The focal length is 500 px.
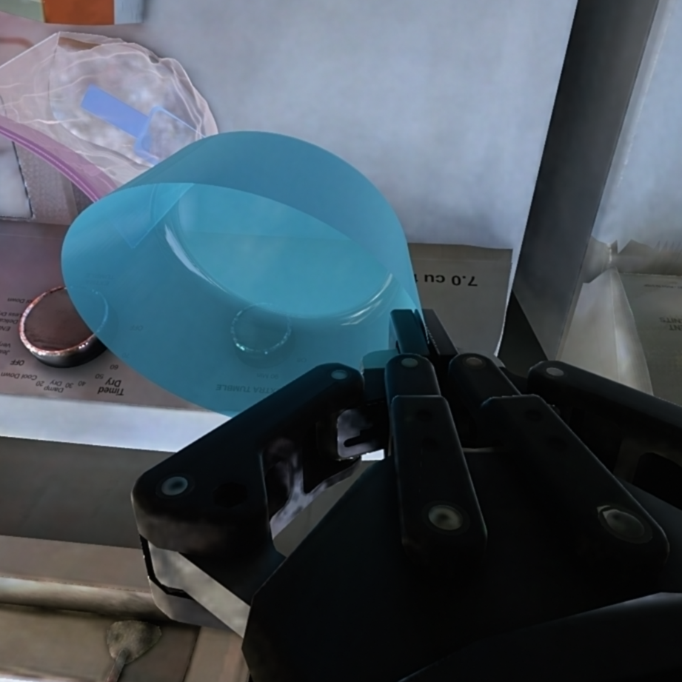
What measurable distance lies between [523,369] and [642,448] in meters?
0.823

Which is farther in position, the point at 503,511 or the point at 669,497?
the point at 669,497

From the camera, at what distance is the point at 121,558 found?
0.515m

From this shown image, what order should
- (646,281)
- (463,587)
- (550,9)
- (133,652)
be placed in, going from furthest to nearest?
1. (133,652)
2. (646,281)
3. (550,9)
4. (463,587)

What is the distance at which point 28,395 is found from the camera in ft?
1.246

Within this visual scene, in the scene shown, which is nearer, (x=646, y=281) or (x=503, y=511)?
(x=503, y=511)

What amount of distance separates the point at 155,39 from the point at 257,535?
435mm

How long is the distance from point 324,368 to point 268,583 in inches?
2.32

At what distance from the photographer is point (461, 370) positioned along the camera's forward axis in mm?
123

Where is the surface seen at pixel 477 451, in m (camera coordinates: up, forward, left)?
(-0.022, 0.100, -0.027)

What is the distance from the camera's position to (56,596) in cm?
50.3

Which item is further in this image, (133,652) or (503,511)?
(133,652)

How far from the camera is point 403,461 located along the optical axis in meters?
0.085

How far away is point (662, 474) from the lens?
0.116 meters

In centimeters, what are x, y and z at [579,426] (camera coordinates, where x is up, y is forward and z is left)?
(-2.2, 12.8, -6.1)

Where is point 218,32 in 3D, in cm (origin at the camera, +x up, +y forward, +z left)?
(24.4, 38.6, 9.6)

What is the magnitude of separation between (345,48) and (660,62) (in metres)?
0.242

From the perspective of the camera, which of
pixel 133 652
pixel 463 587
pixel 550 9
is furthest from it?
pixel 133 652

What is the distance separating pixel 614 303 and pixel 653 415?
1.164 ft

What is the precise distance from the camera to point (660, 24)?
36.9 cm

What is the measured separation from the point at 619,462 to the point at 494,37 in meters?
0.372

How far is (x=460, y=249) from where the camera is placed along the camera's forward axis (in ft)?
1.502

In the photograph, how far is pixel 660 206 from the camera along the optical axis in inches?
16.80
